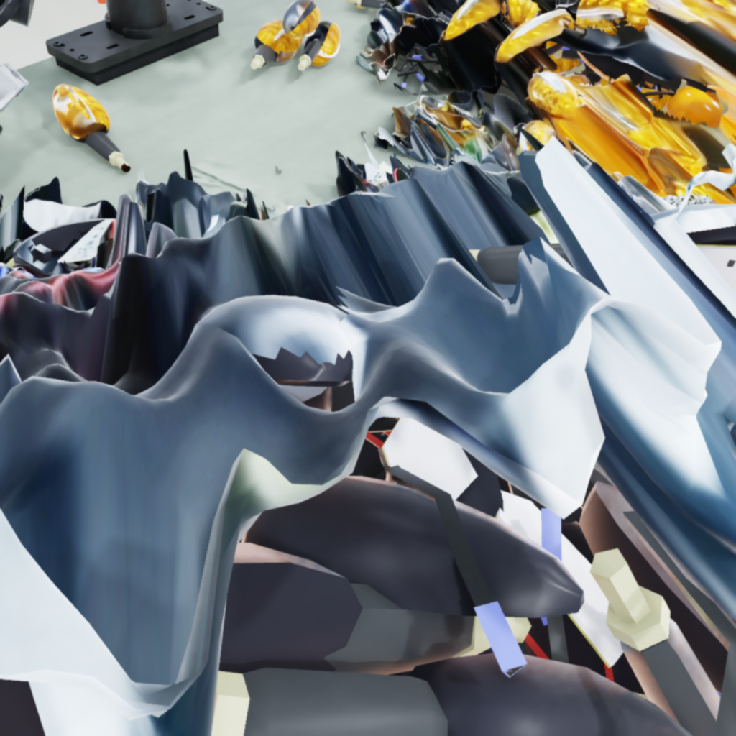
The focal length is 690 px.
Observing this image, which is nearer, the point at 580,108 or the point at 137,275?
the point at 137,275

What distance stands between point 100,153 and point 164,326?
0.489 m

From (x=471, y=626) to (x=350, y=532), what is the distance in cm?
3.4

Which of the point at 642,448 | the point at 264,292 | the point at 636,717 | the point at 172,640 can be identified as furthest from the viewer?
the point at 264,292

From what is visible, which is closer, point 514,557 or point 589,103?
point 514,557

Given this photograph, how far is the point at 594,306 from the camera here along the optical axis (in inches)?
3.50

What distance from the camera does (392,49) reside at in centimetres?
80.4

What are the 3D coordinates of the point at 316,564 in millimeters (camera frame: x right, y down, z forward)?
(-9, 36, 126)

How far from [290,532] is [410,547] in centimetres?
2.8

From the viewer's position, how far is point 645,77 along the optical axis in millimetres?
685

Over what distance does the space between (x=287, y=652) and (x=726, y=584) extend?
0.236ft

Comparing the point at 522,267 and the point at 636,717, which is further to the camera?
the point at 636,717

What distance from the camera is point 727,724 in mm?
110

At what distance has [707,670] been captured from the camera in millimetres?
163

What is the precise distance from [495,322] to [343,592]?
0.179ft

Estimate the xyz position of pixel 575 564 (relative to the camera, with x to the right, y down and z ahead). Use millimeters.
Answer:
(52, 49, 173)

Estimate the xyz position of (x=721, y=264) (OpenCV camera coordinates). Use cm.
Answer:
(10.8, -3.1, 20.9)

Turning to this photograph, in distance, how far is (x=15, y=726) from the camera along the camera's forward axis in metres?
0.100

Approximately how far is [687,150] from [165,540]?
71.0cm

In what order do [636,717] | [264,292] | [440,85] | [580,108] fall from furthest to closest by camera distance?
[440,85] → [580,108] → [264,292] → [636,717]

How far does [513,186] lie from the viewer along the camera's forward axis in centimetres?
27.6

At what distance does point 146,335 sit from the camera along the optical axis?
195 mm

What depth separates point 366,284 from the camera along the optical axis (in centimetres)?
21.3
